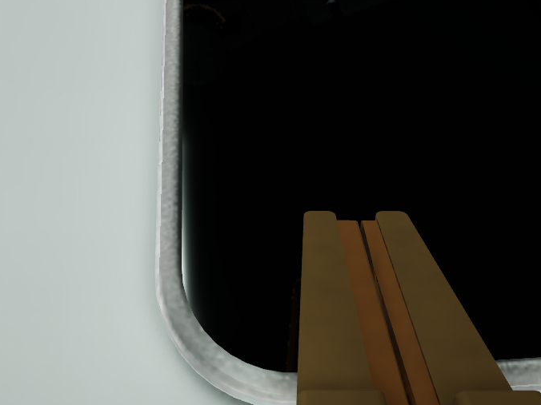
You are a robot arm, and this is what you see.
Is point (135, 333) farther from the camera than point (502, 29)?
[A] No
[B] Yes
A
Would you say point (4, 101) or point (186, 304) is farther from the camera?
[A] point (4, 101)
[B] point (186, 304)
A
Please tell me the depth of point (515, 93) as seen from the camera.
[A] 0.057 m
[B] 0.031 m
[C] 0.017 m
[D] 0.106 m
D
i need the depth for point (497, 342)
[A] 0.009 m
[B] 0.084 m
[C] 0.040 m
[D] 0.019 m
B
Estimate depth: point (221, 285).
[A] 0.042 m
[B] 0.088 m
B
